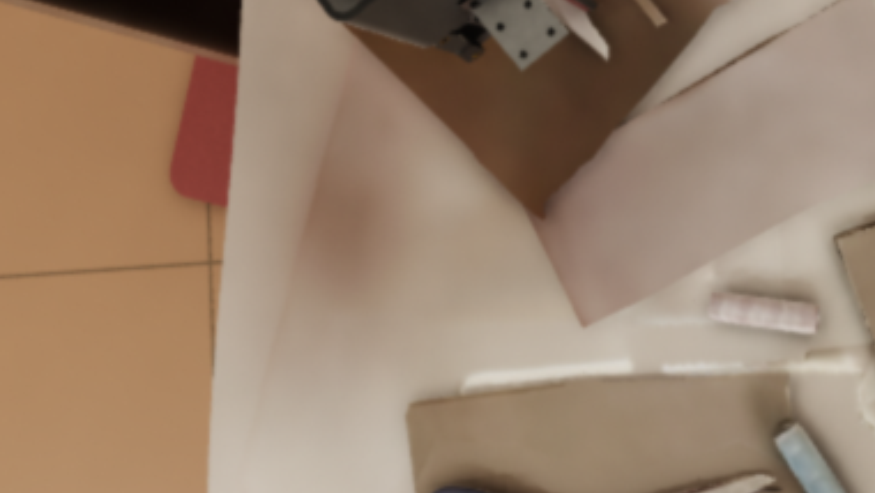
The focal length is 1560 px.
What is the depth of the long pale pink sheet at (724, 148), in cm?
81.8
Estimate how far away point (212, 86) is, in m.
1.808
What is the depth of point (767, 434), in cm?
79.8
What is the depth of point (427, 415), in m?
0.865
